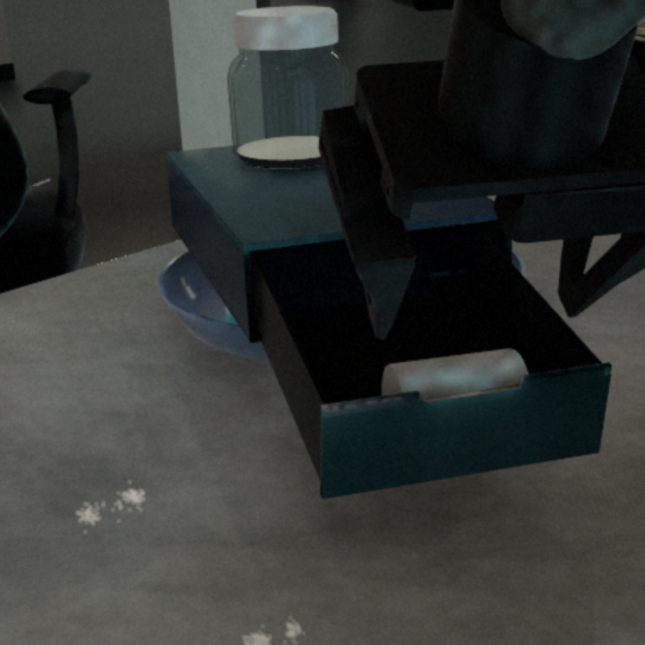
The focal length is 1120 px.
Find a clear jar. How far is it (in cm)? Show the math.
Position in the image: (307, 79)
Edge pixels: (286, 50), (292, 168)
Apparent size = √((292 - 286)² + (168 - 50)²) = 118 px
True size ≈ 7.5 cm
Depth = focal length · true size / apparent size = 1120 · 7.5 / 118 = 71.2 cm
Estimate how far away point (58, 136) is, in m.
1.995
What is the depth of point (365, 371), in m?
0.562
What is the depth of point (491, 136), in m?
0.352
